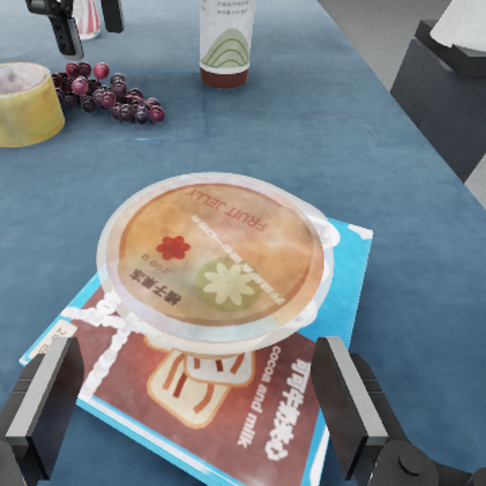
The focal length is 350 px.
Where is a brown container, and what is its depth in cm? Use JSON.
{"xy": [227, 42], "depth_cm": 42.2}
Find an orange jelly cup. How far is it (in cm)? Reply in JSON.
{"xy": [249, 250], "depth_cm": 13.4}
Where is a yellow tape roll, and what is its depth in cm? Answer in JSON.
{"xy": [2, 107], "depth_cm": 33.9}
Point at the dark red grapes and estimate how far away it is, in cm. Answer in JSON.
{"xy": [83, 87], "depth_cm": 40.0}
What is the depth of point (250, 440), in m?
0.139
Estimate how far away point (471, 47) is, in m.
0.505
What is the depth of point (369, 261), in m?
0.266
